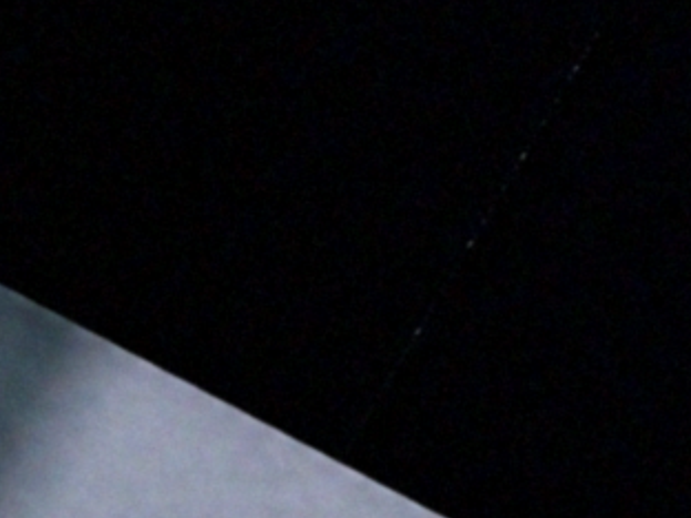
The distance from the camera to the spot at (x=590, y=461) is 37 inches.
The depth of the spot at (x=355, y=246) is 36 inches.
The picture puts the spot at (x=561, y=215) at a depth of 35 inches.
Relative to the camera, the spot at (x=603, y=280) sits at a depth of 36 inches.
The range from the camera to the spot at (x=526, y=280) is 36 inches.
